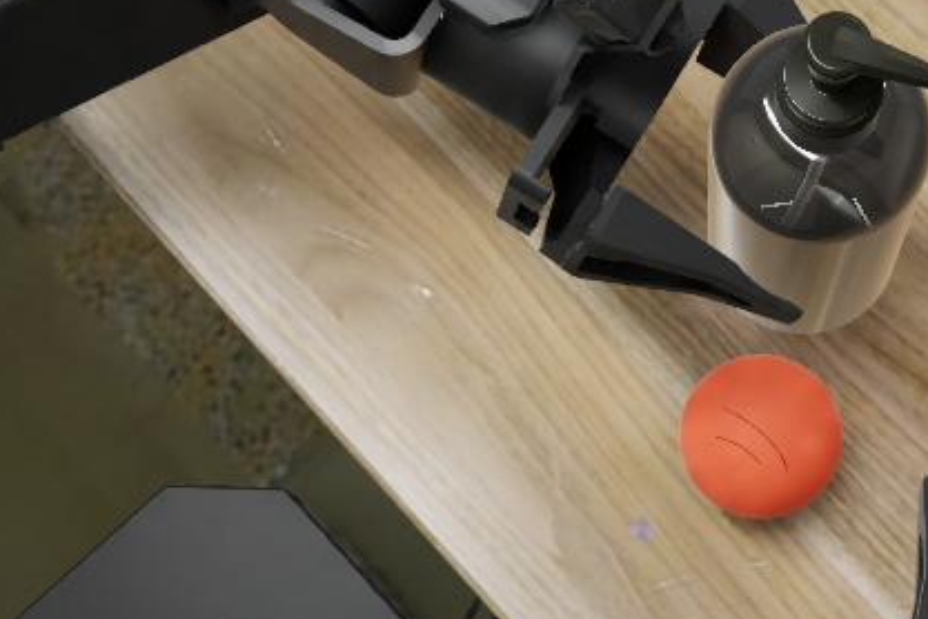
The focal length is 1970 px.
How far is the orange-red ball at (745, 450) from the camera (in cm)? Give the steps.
True size: about 6.1 cm
Edges: (702, 494), (817, 378)
Size in the image = sqrt((817 - 702)^2 + (494 - 378)^2) = 163 px
Depth = focal length * true size / size in the image = 1970 * 6.1 / 163 = 73.7 cm
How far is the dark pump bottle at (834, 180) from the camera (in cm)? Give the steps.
True size: about 6.5 cm
Edges: (708, 130), (914, 212)
Size in the image = sqrt((914 - 708)^2 + (212 - 130)^2) = 222 px
Depth = focal length * true size / size in the image = 1970 * 6.5 / 222 = 57.7 cm
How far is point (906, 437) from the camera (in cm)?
77.4
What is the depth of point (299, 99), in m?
0.812
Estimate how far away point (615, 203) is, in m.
0.602
